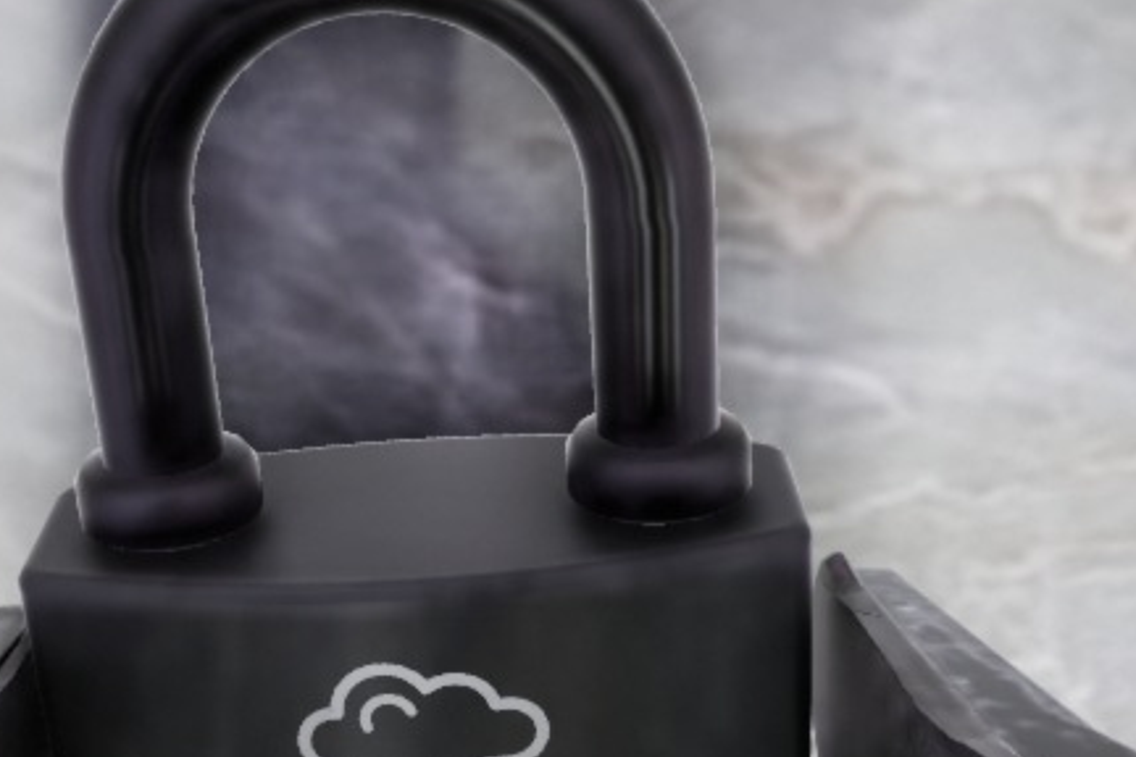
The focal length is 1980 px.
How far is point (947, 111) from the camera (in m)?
0.15
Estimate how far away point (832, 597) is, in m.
0.14
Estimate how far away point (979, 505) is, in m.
0.17
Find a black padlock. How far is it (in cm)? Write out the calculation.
Location: (587, 682)
Edge pixels: (31, 546), (798, 492)
Apparent size = sqrt((798 - 31)**2 + (546 - 492)**2) = 769 px
Physical size ~ 5.2 cm
Distance from the camera = focal length * physical size / apparent size = 1980 * 5.2 / 769 = 13.4 cm
